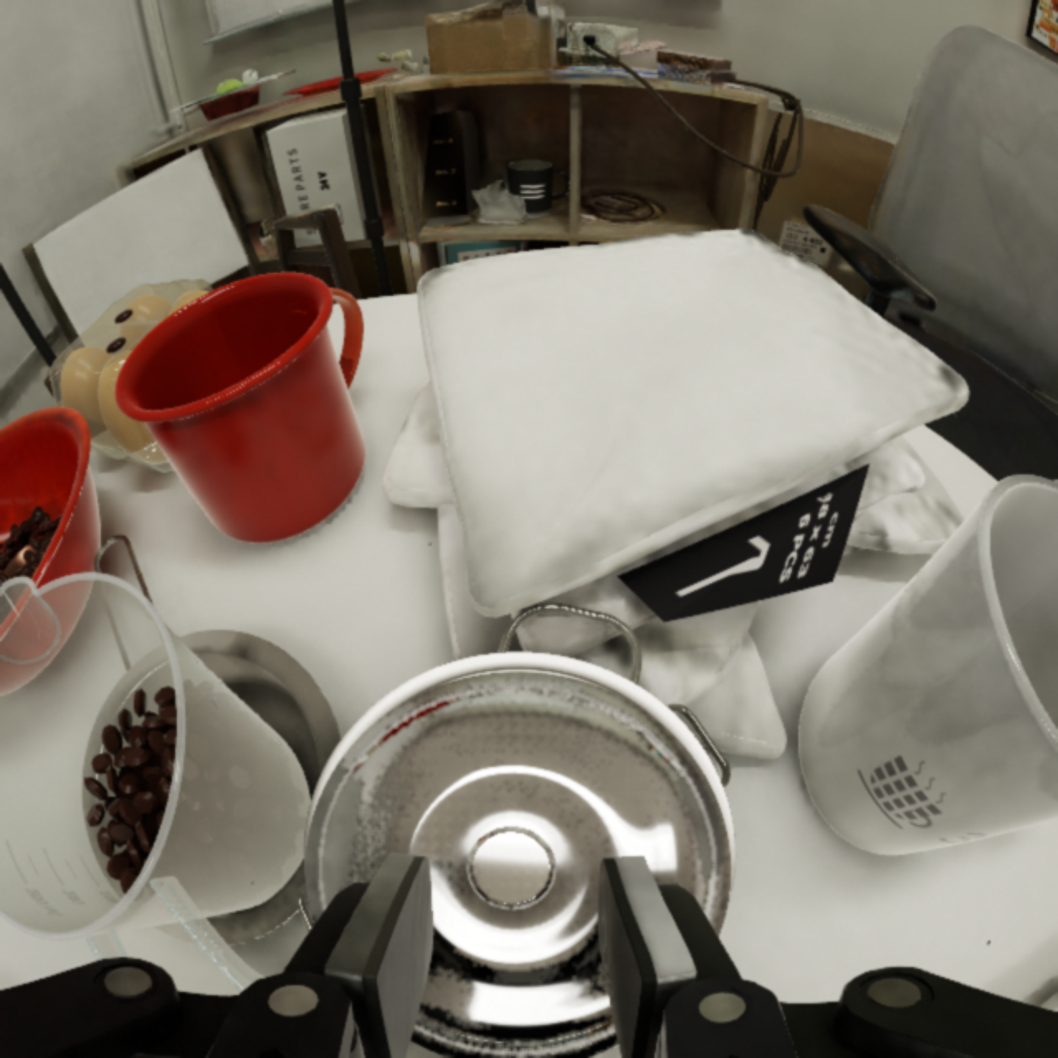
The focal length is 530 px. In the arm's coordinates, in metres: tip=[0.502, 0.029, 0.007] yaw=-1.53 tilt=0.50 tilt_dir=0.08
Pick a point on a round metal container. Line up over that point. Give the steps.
Round metal container: pixel (600, 675)
Where the gripper would land: (518, 898)
Gap right in the image ≈ 0.019 m
Gap up in the image ≈ 0.052 m
Image right, in the arm's axes = (cos(yaw), sin(yaw)) = (cos(-1.53), sin(-1.53)) = (0.041, -0.999)
Image up, in the arm's axes = (-sin(yaw), cos(yaw)) = (0.999, 0.041)
Move = gap right × image right + gap up × image up = 0.019 × (0.041, -0.999) + 0.052 × (0.999, 0.041) = (0.053, -0.017) m
Goal = tip + move = (0.502, 0.029) + (0.053, -0.017) = (0.555, 0.012) m
Distance to move = √(0.053² + (-0.017)²) = 0.056 m
Lined up already (within 0.02 m)? 0.056 ≥ 0.02, so no
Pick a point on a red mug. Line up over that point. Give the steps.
Red mug: pixel (257, 460)
Where the gripper would land: (518, 898)
Gap right in the image ≈ -0.093 m
Gap up in the image ≈ 0.124 m
Image right, in the arm's axes = (cos(yaw), sin(yaw)) = (cos(-1.53), sin(-1.53)) = (0.041, -0.999)
Image up, in the arm's axes = (-sin(yaw), cos(yaw)) = (0.999, 0.041)
Move = gap right × image right + gap up × image up = -0.093 × (0.041, -0.999) + 0.124 × (0.999, 0.041) = (0.120, 0.098) m
Goal = tip + move = (0.502, 0.029) + (0.120, 0.098) = (0.622, 0.127) m
Distance to move = √(0.120² + 0.098²) = 0.155 m
Lined up already (within 0.02 m)? 0.155 ≥ 0.02, so no
